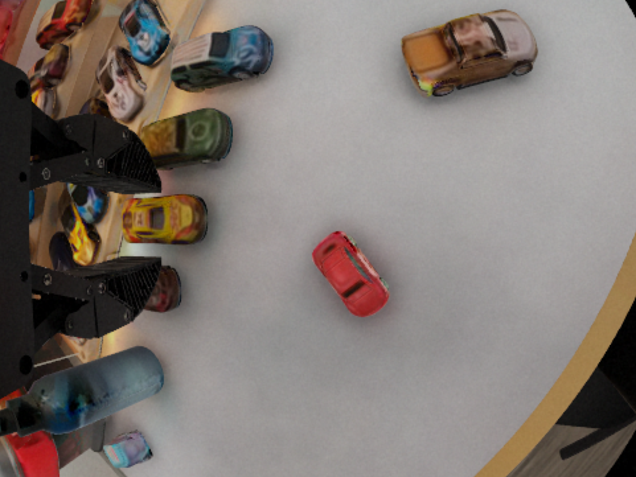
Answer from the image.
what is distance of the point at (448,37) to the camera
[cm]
The camera is 12.2 centimetres from the point at (448,37).
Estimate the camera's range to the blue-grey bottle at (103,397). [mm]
I'd say 167 millimetres.
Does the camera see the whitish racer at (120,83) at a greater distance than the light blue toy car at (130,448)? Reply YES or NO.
NO
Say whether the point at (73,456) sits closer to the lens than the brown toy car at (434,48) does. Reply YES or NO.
NO
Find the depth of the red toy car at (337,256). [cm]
About 15.1 centimetres from the camera.
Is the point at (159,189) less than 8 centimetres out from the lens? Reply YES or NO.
NO
